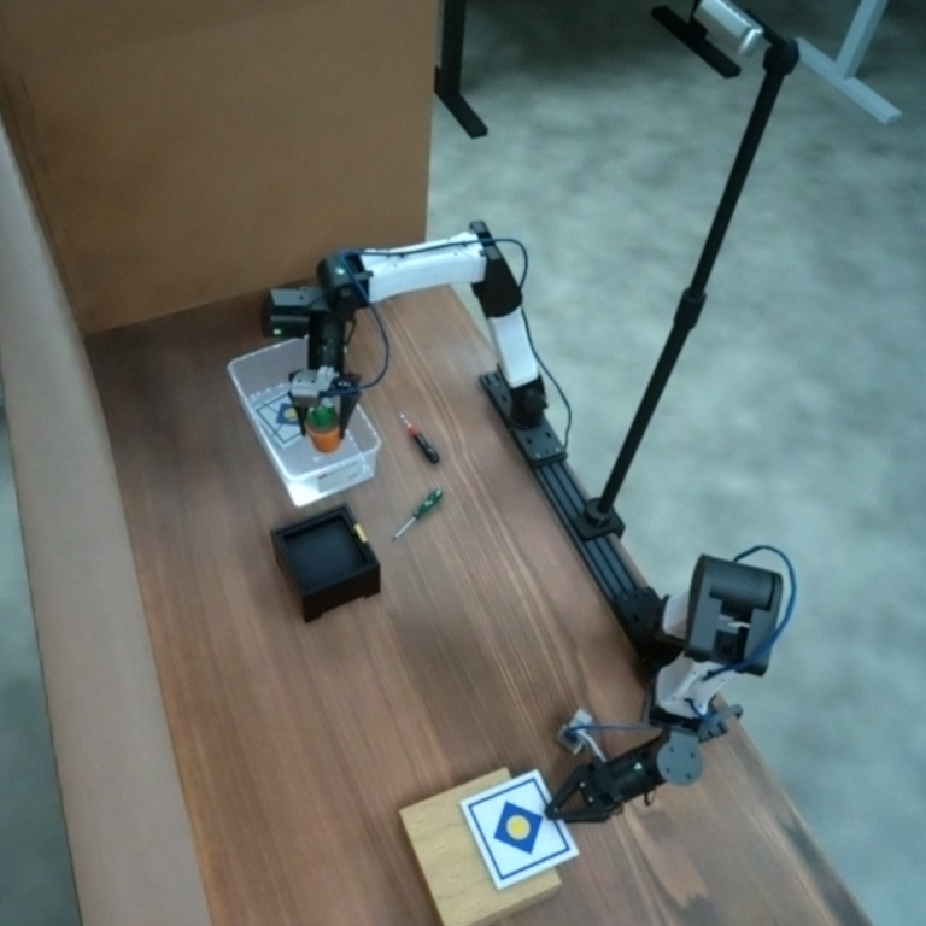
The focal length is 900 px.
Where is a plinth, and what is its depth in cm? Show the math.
Pixel: (323, 560)
Edges: (308, 516), (345, 603)
Apparent span = sqrt((345 - 308)^2 + (603 - 516)^2) = 95 px
True span ≈ 15.7 cm
Distance = focal length * true span / apparent span = 900 * 15.7 / 95 = 148.7 cm
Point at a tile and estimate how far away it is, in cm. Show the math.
Pixel: (508, 824)
Edges: (478, 846), (546, 816)
Apparent span = sqrt((546 - 478)^2 + (846 - 816)^2) = 74 px
True span ≈ 10.2 cm
Distance = focal length * true span / apparent span = 900 * 10.2 / 74 = 124.1 cm
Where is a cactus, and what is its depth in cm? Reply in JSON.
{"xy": [323, 438], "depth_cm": 138.1}
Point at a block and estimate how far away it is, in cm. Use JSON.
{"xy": [428, 821], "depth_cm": 122.5}
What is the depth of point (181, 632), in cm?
147.6
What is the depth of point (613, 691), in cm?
141.3
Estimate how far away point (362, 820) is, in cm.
129.6
